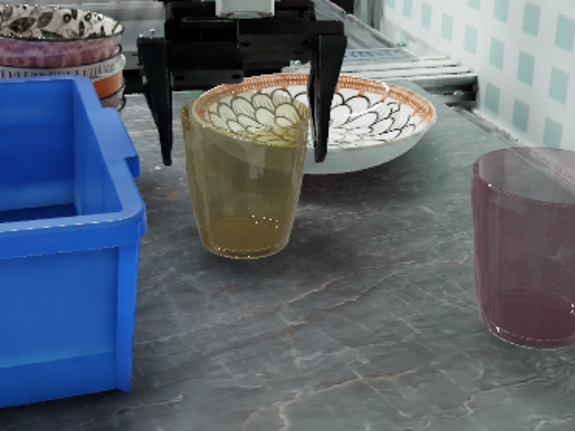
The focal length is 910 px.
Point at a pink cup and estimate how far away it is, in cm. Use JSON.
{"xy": [544, 210], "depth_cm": 45.2}
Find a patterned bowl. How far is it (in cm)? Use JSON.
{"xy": [51, 30], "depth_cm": 72.9}
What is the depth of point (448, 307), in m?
0.533
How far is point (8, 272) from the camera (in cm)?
41.2
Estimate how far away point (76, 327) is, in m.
0.434
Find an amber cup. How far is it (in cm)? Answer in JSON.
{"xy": [264, 141], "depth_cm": 54.6}
